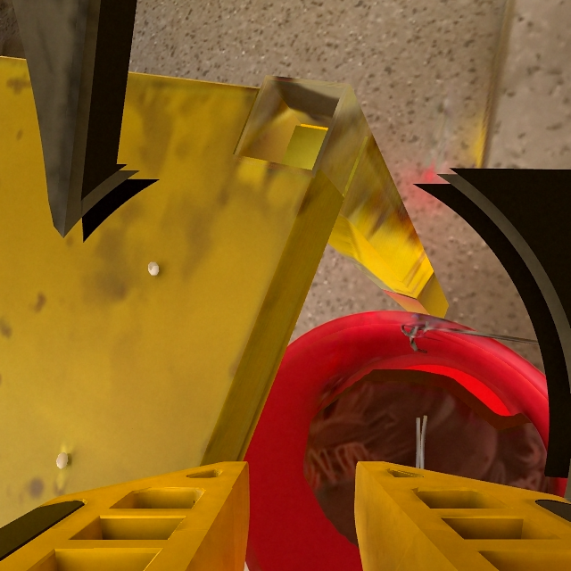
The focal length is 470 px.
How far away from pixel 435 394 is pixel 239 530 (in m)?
0.41

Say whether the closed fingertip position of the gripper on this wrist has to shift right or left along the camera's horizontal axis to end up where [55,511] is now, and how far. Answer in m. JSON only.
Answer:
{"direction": "left", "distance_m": 0.034}

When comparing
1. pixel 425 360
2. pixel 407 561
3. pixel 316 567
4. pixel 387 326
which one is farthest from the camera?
pixel 425 360

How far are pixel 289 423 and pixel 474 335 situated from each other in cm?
20.4

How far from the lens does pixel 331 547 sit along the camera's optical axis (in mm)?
450

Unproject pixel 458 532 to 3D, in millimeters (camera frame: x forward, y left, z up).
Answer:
(60, -22, -32)

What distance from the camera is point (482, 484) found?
0.245ft

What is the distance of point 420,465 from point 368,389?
0.08 m

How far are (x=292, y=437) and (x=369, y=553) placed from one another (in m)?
0.40

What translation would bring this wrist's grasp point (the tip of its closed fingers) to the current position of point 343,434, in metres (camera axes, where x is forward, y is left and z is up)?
(0.369, -0.054, -0.107)

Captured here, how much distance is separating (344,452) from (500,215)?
478 mm

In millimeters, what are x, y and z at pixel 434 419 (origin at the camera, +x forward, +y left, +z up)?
(442, -142, -127)

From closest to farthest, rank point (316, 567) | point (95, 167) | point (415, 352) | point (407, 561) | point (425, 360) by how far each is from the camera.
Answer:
point (95, 167) → point (407, 561) → point (316, 567) → point (415, 352) → point (425, 360)

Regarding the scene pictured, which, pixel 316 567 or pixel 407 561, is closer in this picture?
pixel 407 561

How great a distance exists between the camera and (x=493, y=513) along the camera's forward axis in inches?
2.40

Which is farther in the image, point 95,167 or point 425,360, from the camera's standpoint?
point 425,360

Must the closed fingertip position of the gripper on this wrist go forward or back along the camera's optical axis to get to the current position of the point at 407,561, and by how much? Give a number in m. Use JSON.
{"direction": "back", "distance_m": 0.035}

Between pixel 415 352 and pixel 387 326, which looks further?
pixel 415 352

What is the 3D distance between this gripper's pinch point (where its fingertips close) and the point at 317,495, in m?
0.40

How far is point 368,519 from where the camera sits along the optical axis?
83 mm

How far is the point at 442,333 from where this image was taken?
0.35m

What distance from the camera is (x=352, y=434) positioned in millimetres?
462

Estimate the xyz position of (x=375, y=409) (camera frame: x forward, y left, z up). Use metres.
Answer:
(0.461, -0.089, -0.122)

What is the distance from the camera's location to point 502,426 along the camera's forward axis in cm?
44.0

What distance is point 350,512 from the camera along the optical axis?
17.62 inches

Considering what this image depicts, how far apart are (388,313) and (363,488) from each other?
0.916ft

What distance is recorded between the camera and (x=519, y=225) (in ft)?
0.05
